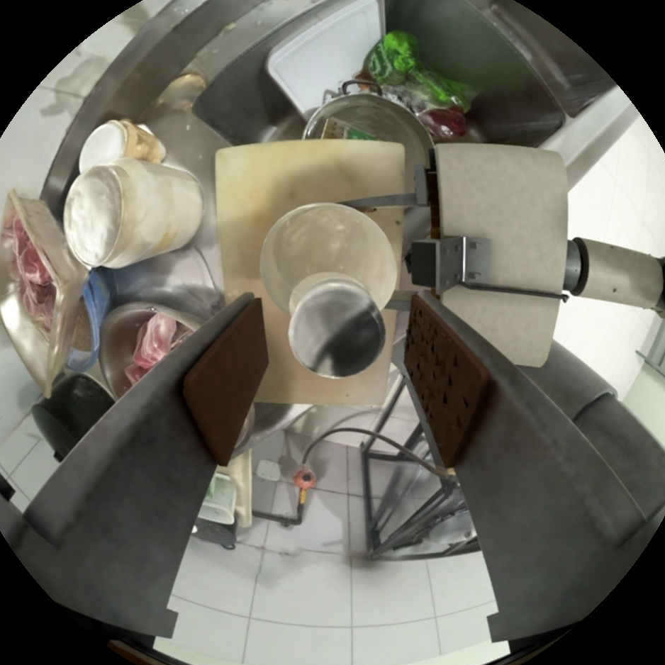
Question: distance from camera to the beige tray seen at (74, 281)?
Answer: Roughly 18.6 cm from the viewpoint.

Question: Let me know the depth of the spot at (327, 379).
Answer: 37.7 cm or so.

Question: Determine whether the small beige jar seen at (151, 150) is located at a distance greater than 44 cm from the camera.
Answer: No

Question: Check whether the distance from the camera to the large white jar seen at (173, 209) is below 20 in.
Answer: Yes

